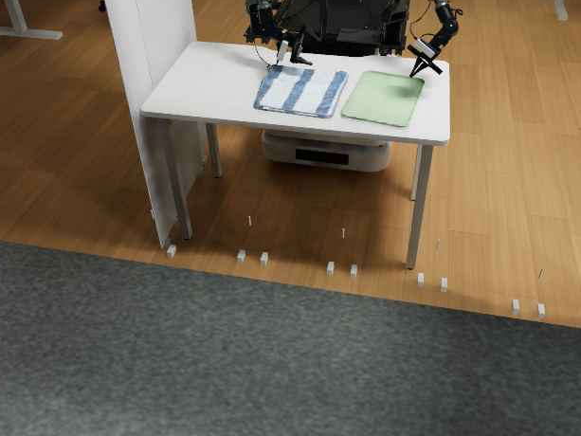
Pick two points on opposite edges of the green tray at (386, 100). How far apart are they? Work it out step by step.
Real span ≈ 26.5 cm
Edge pixels: (351, 91), (416, 104)
Span in the image = sqrt((416 - 351)^2 + (104 - 91)^2) = 66 px
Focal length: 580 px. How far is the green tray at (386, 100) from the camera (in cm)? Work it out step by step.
Distance = focal length * real span / span in the image = 580 * 26.5 / 66 = 232.9 cm
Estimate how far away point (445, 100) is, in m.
2.288
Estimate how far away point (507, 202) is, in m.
2.933
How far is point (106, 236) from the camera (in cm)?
275.9
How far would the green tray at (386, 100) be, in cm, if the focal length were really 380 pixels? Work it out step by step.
Distance = focal length * real span / span in the image = 380 * 26.5 / 66 = 152.6 cm
